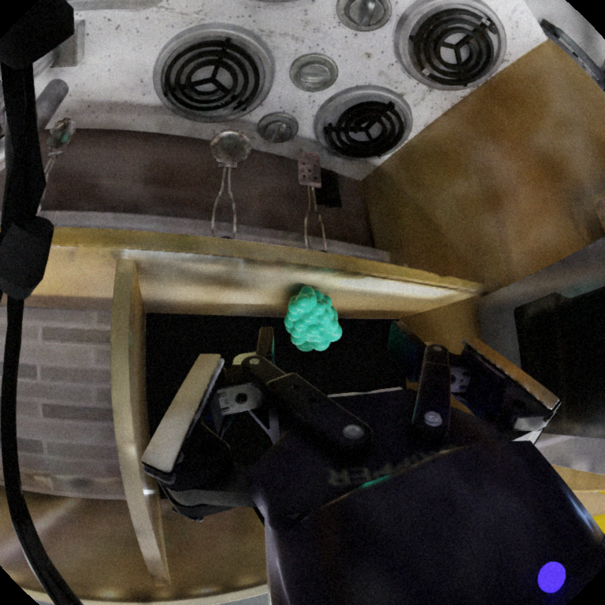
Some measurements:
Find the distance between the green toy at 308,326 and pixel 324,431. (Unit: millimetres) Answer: 118 millimeters.
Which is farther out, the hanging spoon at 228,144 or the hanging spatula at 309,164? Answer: The hanging spatula.
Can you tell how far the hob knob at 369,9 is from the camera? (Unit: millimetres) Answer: 138 millimeters.
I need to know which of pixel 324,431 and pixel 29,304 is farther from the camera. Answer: Pixel 29,304.
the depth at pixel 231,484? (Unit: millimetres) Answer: 63 millimeters.
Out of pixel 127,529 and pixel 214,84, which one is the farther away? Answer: Pixel 214,84.
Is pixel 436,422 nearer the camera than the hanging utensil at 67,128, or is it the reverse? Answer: Pixel 436,422.
